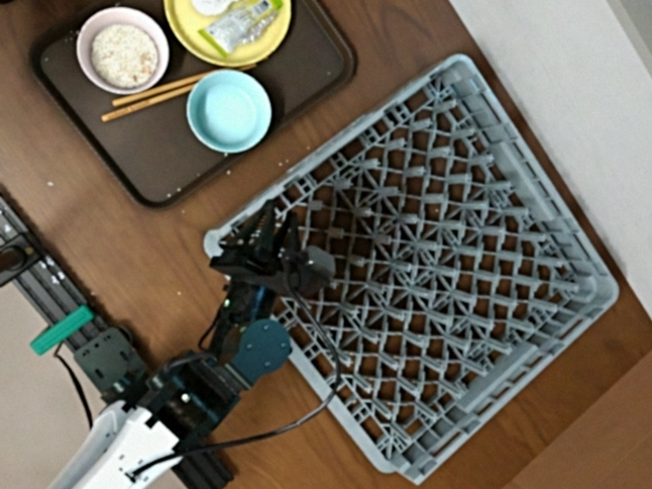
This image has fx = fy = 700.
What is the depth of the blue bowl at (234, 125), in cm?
99.5
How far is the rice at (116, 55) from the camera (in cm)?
94.8
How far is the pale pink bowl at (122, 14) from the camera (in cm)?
97.5
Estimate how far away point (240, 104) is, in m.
1.074
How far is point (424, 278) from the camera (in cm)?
116.9
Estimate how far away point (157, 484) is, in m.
1.769
